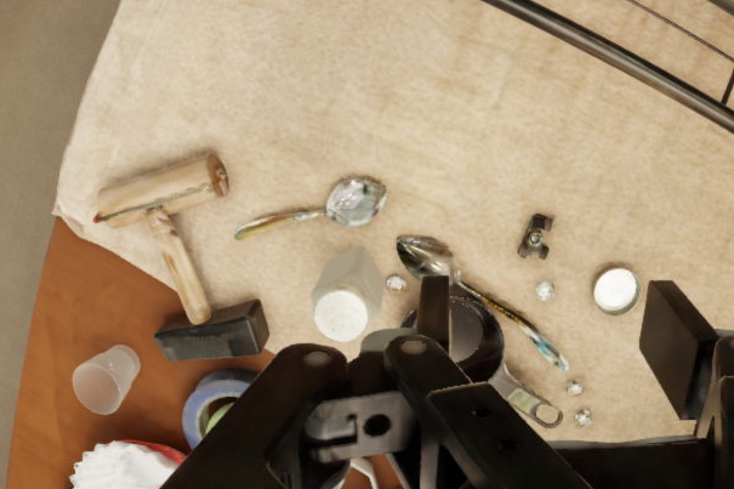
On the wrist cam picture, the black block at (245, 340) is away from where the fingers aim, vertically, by 17.5 cm down.
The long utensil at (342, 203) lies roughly 37.8 cm from the fingertips.
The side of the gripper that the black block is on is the left.
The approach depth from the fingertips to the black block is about 30.5 cm.
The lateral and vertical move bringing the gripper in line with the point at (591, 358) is 11.4 cm to the right and 21.7 cm down.
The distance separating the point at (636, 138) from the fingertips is 39.8 cm.
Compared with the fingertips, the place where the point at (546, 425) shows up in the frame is lower.
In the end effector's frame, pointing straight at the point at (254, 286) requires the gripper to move down.
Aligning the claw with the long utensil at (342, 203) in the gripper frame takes 10.9 cm to the left and 6.9 cm down.
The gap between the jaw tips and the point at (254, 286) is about 42.5 cm.
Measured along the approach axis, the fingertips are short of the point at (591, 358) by 35.0 cm.
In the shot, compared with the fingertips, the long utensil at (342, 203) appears higher.
